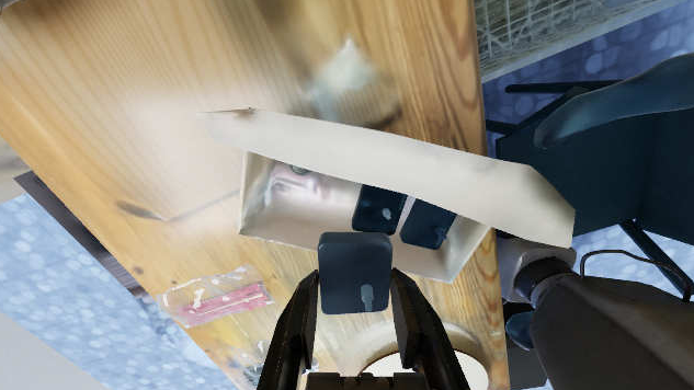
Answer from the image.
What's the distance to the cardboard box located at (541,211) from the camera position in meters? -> 0.146 meters
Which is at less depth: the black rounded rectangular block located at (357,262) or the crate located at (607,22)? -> the black rounded rectangular block
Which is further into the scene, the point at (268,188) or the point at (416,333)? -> the point at (268,188)
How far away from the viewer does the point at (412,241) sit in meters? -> 0.227 meters
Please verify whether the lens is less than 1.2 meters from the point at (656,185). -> yes
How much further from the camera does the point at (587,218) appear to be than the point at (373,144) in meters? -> 0.530 meters
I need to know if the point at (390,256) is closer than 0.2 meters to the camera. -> yes
